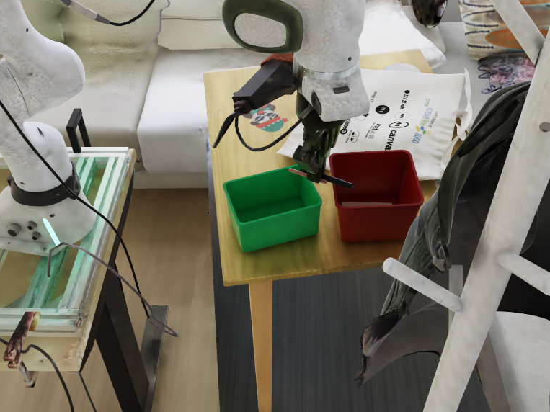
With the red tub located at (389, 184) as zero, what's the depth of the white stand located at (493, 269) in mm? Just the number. -463
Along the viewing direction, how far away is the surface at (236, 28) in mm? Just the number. 794
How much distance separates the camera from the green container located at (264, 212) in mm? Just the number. 1097
